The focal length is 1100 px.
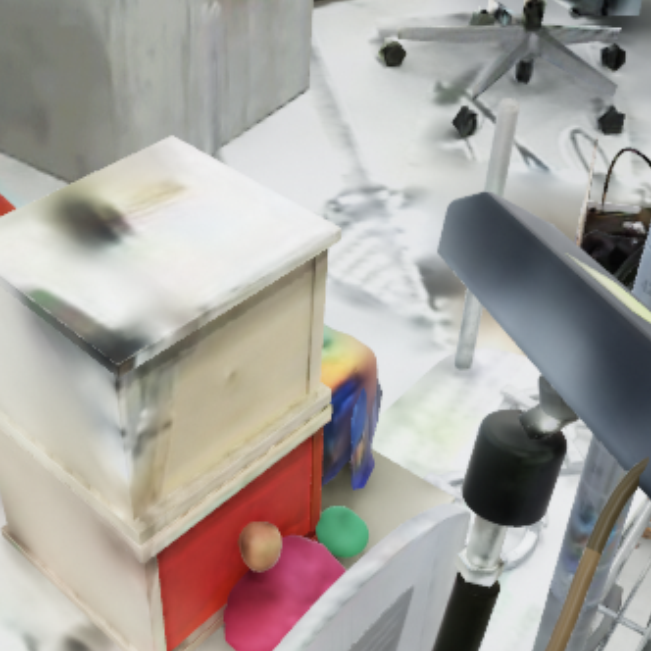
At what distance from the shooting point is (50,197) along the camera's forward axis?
1.681 ft

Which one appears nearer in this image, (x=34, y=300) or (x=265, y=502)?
(x=34, y=300)

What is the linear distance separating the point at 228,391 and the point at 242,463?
1.71 inches

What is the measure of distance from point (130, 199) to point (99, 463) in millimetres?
122

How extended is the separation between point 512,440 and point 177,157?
10.93 inches

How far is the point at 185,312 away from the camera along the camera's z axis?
449 mm

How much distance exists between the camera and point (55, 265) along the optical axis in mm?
471

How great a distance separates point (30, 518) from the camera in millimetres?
583

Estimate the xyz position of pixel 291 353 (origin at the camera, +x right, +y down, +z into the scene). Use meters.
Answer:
(-0.016, 0.014, 0.529)

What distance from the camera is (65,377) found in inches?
18.55

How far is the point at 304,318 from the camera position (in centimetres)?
52.5

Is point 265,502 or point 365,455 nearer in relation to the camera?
point 265,502

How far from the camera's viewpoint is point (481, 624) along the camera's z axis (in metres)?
0.36

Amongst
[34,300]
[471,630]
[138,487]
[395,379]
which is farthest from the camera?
[395,379]

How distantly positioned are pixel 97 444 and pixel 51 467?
53 millimetres

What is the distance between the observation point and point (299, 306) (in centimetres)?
51.6

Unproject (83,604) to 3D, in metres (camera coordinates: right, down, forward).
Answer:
(-0.125, 0.144, 0.579)
